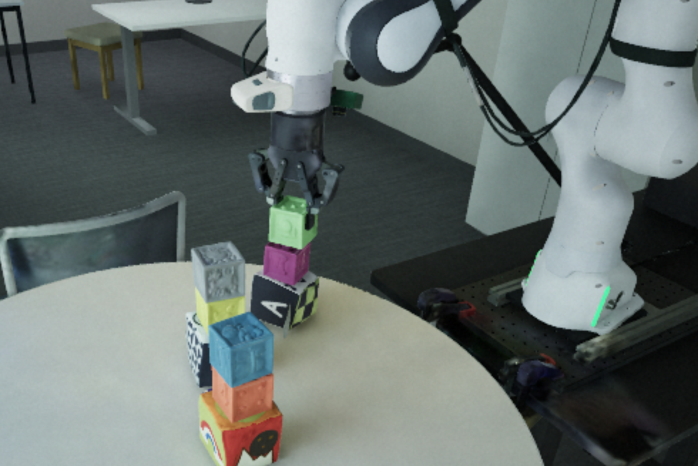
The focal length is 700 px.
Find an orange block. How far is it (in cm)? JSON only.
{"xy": [242, 399], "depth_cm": 80.6}
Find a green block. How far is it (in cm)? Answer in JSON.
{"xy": [291, 211], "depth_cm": 100.7}
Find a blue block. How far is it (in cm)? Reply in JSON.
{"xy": [234, 359], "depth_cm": 76.6}
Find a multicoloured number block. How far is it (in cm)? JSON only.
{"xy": [244, 445], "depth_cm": 82.3}
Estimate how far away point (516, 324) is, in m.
1.25
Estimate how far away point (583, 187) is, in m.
1.10
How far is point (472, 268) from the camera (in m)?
1.43
